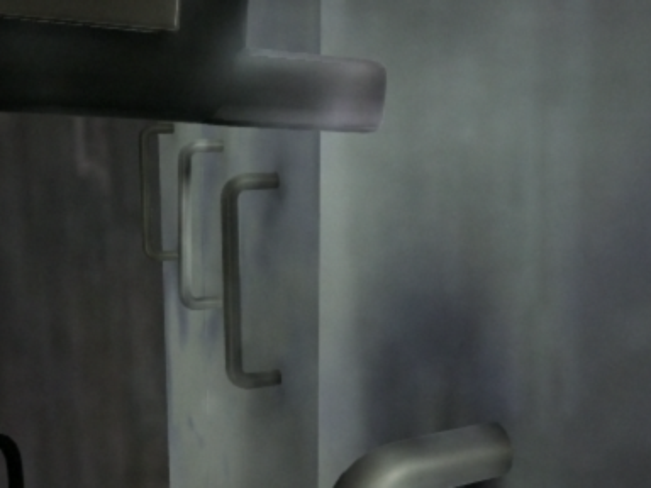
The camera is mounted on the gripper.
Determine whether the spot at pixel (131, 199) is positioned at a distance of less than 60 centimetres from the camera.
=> no
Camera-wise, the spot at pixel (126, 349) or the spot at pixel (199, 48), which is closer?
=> the spot at pixel (199, 48)
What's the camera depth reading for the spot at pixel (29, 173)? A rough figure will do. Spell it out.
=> eighty centimetres
